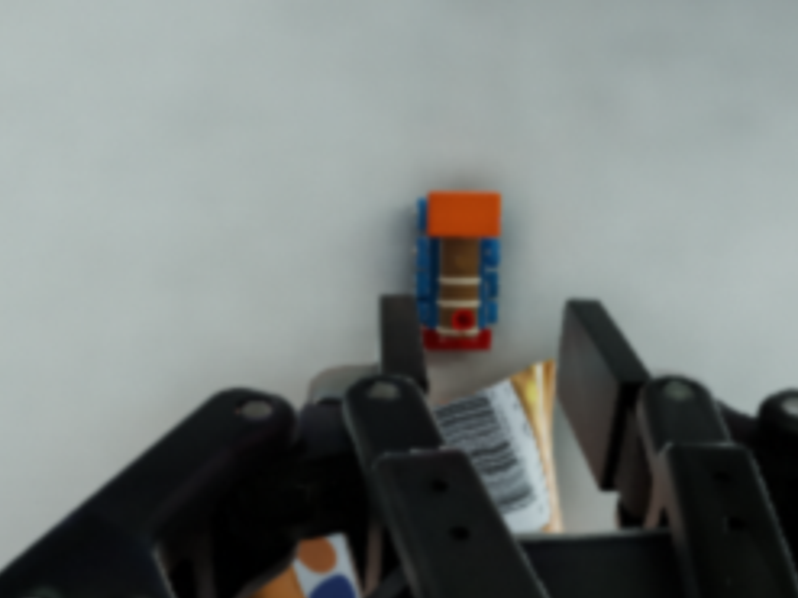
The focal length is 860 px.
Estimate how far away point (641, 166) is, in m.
0.197
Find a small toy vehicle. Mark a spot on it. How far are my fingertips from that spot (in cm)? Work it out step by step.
Where the fingertips would meet: at (485, 339), depth ≈ 17.1 cm
Small toy vehicle: at (460, 311), depth ≈ 18.0 cm
Forward = object depth - fingertip depth = 18.0 - 17.1 = 0.9 cm
Right of the fingertips ≈ -0.4 cm
Down from the fingertips ≈ -0.5 cm
Straight-line distance = √(forward² + right² + down²) = √(0.9² + (-0.4)² + (-0.5)²) = 1.1 cm
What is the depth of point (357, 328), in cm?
19.5
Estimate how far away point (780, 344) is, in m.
0.199
